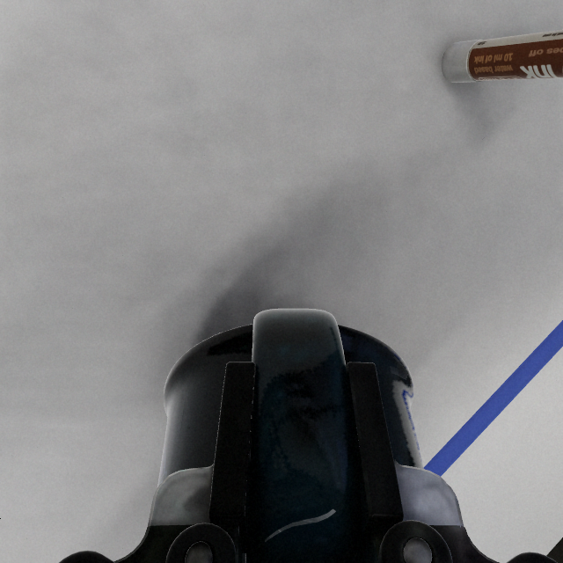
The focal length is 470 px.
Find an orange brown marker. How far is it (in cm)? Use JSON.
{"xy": [504, 61], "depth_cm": 19.5}
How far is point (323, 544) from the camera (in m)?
0.09
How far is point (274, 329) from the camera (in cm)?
12.5
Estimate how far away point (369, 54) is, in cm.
20.9
